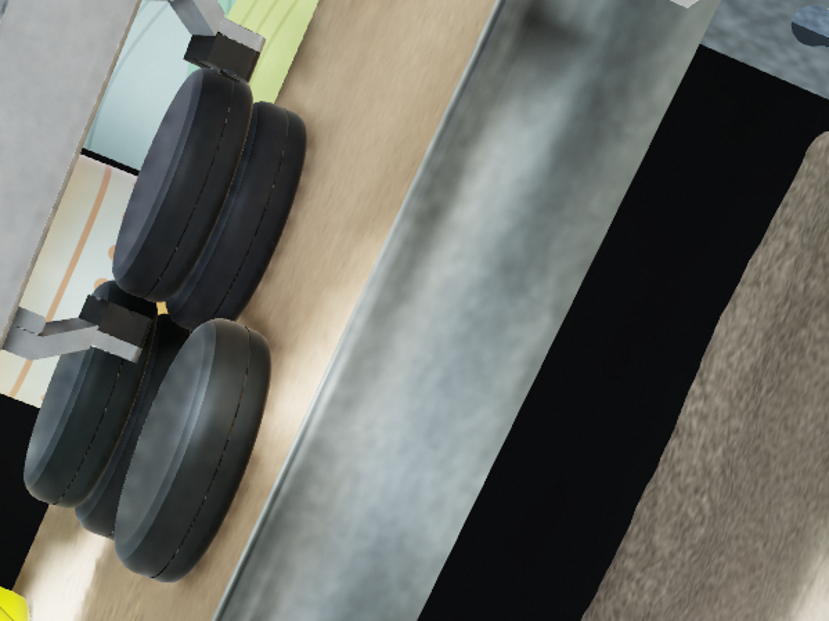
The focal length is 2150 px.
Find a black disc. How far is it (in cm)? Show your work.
Position in the image: (206, 386)
Edge pixels: (146, 576), (240, 324)
Span in pixels = √((240 − 146)² + (576 − 324)²) = 269 px
Physical span ≈ 7.7 cm
Depth = focal length × physical span ÷ span in pixels = 2150 × 7.7 ÷ 269 = 61.5 cm
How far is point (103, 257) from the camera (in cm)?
79.0
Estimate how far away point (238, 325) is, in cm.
62.4
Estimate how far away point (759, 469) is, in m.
0.704
